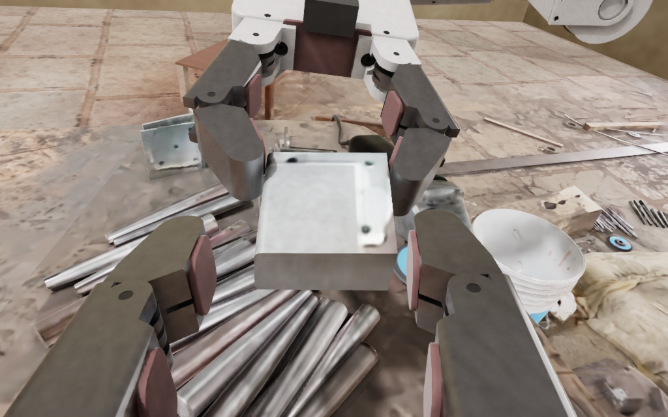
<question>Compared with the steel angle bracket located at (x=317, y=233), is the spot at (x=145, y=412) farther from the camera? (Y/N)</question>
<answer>N</answer>
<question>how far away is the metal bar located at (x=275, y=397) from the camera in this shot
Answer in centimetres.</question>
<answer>29.8 cm</answer>
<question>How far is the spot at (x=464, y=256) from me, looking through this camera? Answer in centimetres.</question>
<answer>15.9 cm</answer>
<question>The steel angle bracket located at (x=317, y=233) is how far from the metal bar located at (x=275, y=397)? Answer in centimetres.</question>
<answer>16.0 cm</answer>
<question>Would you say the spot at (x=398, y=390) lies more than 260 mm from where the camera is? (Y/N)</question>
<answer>Y</answer>
